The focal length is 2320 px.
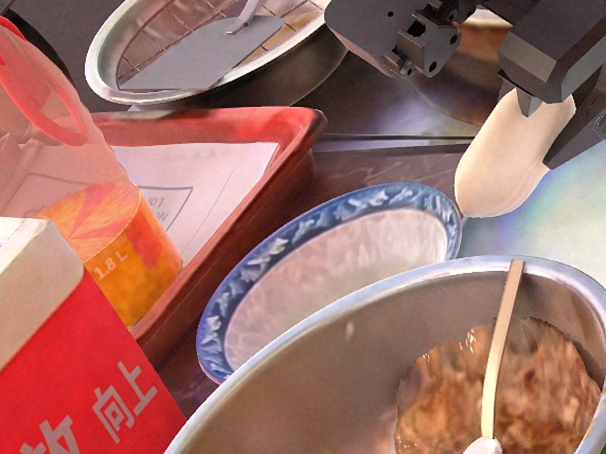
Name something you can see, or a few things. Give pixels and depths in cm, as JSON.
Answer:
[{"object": "metal spatula", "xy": [250, 29], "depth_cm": 170.9}]

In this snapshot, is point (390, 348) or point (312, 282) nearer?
point (390, 348)

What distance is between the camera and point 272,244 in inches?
56.50

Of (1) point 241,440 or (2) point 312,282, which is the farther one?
(2) point 312,282

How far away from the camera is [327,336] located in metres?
1.244

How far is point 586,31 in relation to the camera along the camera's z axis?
121.6cm

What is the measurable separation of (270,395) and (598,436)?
24.9 cm

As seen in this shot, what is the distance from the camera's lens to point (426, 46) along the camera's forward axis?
119.2 cm

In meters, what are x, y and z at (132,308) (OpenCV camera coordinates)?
(-0.109, 0.052, 1.490)

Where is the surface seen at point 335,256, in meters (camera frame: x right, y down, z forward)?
(0.020, 0.018, 1.429)

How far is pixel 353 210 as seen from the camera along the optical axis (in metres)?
1.425

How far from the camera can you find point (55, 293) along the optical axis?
1.319m

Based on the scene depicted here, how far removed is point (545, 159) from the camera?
53.08 inches

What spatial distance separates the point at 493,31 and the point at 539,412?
376 millimetres

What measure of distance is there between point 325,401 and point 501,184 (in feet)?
0.589

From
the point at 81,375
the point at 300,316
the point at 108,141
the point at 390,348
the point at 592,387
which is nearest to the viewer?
the point at 592,387

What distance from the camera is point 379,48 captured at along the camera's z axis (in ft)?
3.969

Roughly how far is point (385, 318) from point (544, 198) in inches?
7.79
